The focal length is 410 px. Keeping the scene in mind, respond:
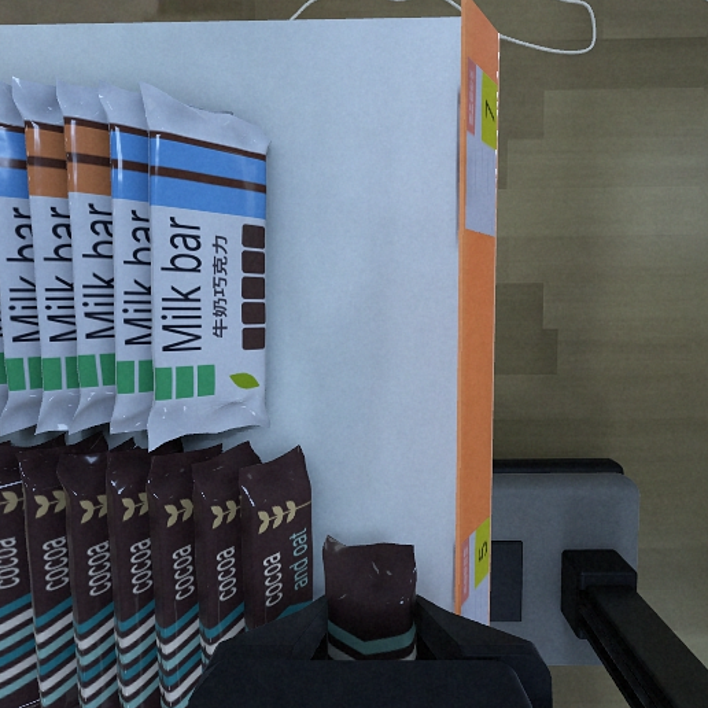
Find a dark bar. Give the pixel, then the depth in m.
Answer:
(181, 653), 0.202 m

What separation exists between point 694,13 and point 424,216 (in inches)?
55.28

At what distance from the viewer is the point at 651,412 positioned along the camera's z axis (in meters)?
1.124

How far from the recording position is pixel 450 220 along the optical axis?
0.197m

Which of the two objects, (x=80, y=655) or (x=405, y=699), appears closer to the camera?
(x=405, y=699)

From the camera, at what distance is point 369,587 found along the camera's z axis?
0.159 metres

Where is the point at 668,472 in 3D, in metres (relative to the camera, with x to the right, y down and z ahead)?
(0.881, 0.327, 1.144)

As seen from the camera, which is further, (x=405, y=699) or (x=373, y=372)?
(x=373, y=372)

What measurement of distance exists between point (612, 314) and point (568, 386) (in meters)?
0.225

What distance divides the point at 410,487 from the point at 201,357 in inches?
4.83

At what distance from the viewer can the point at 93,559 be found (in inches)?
7.80

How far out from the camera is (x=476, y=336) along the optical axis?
0.659ft

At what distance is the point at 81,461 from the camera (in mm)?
202

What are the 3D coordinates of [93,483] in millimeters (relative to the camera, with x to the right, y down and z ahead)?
(-120, 59, 197)

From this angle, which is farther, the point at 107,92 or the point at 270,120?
the point at 270,120

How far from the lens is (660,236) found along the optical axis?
1.060m

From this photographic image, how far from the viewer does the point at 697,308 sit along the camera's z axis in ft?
3.545

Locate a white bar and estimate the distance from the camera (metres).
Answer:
(217, 179), 0.181 metres

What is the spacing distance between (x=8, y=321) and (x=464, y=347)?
200 mm
